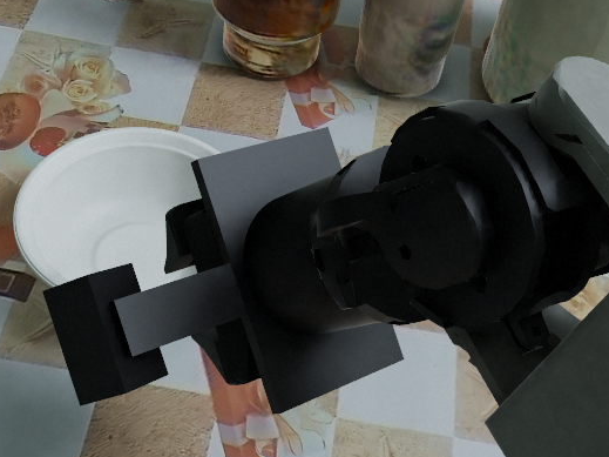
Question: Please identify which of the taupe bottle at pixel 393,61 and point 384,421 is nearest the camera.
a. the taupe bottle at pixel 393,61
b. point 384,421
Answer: b

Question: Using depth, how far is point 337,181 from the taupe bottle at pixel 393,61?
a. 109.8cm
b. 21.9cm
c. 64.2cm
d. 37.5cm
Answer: d

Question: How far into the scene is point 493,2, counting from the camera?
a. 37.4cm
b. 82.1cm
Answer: b

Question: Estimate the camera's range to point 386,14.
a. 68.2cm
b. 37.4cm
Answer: a

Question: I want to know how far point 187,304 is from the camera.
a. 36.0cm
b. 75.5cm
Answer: a

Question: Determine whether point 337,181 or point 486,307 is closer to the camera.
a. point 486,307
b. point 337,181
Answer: a

